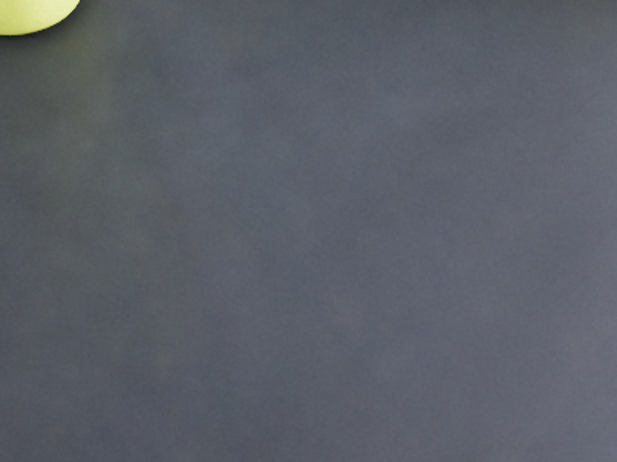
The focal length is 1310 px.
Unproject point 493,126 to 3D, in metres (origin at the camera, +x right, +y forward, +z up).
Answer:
(0.040, 0.281, 0.023)

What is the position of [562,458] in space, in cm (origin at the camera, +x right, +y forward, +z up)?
(4.3, 22.8, -3.8)

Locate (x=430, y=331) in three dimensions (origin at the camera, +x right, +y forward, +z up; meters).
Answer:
(0.023, 0.246, -0.018)

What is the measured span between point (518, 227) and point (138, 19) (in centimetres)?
10.8

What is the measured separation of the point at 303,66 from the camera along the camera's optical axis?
0.296m

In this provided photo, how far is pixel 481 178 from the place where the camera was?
0.271 metres

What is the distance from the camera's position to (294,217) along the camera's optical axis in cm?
26.6

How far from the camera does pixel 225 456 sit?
0.756 feet

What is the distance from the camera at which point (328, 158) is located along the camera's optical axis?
0.277 metres

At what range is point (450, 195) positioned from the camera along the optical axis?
268 millimetres

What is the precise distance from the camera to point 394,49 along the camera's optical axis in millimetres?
299

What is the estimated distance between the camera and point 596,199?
0.873ft

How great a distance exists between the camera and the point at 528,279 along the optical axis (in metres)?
0.253
